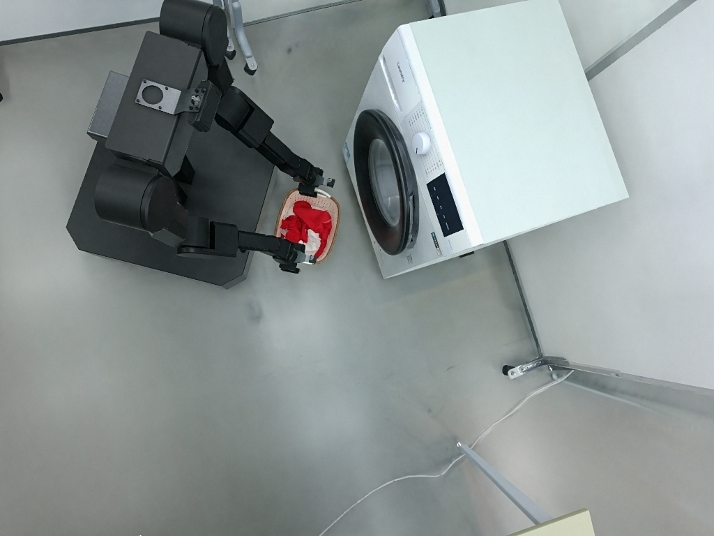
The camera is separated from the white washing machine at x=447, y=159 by 107 cm.
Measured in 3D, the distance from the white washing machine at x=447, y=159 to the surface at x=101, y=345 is 146 cm.
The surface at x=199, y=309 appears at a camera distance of 173 cm.
